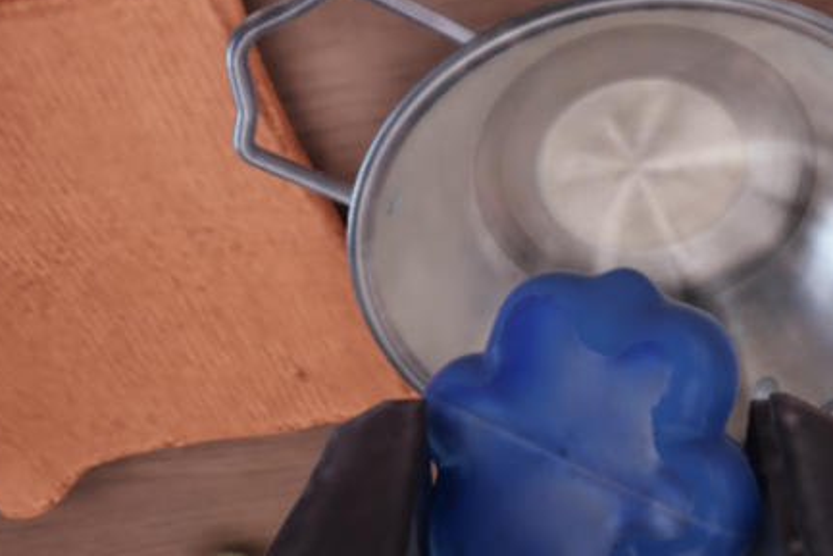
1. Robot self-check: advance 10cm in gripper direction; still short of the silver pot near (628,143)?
no
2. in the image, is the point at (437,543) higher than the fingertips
no
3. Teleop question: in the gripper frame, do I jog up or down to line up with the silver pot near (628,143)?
up
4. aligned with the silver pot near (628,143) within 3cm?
yes
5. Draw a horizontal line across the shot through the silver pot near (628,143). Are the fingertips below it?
yes
